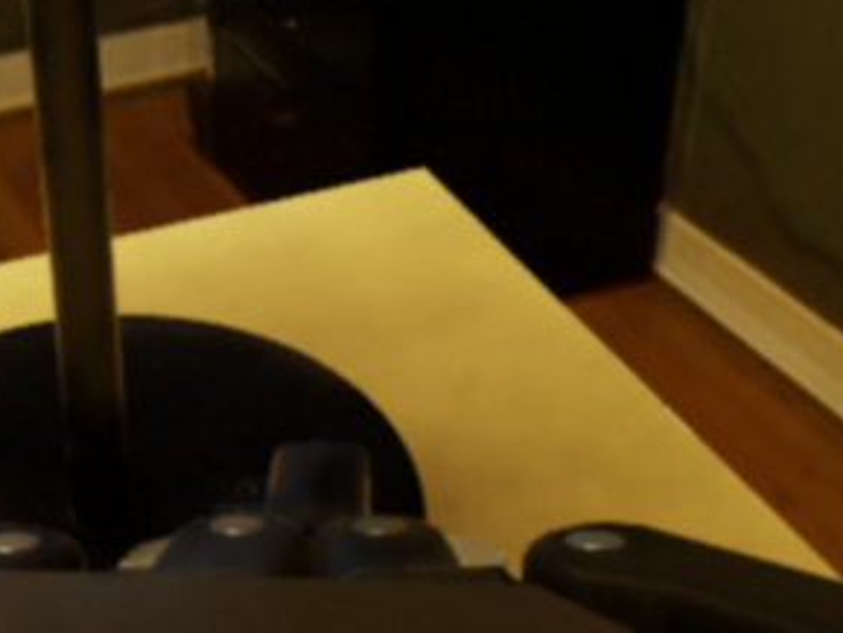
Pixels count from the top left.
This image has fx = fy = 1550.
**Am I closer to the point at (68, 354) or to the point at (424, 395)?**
point at (68, 354)

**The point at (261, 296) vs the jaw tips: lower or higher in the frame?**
higher

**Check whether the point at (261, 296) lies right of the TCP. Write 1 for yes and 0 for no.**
0

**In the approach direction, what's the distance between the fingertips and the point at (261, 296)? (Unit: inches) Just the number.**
8

